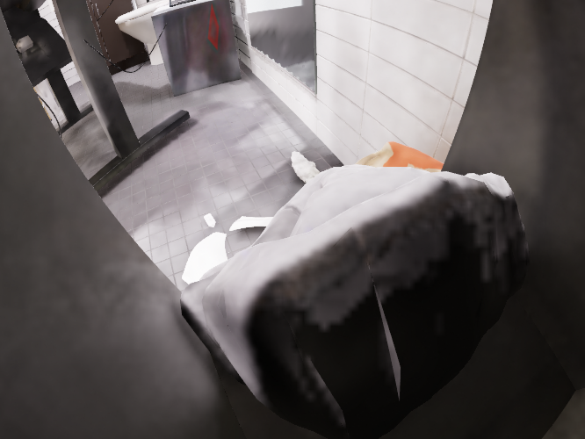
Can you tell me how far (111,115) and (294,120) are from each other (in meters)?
0.65

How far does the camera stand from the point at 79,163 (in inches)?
37.37

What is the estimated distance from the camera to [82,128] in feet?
3.78

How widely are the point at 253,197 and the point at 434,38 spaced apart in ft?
1.93

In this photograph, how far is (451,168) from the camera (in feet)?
0.55

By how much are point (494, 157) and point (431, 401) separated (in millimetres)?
141

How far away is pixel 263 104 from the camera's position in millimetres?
1087

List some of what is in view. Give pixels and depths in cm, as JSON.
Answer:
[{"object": "crumpled tissue", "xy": [309, 168], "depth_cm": 78.5}, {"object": "crumpled cloth", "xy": [429, 274], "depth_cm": 6.2}, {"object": "large grey box", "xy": [196, 61], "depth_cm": 111.5}]

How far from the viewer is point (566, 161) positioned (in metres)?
0.09

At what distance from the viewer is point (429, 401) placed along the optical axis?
4.48 inches

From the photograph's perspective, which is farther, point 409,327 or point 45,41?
point 45,41

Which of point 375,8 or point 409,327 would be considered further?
point 375,8

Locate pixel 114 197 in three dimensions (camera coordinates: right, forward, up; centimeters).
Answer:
(-60.0, 80.2, 6.7)

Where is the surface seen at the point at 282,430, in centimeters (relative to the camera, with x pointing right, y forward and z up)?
(-0.5, 11.3, -10.8)

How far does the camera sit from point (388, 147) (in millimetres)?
395

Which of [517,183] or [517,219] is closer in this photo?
[517,219]

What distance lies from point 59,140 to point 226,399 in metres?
0.14

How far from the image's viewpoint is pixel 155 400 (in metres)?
0.06
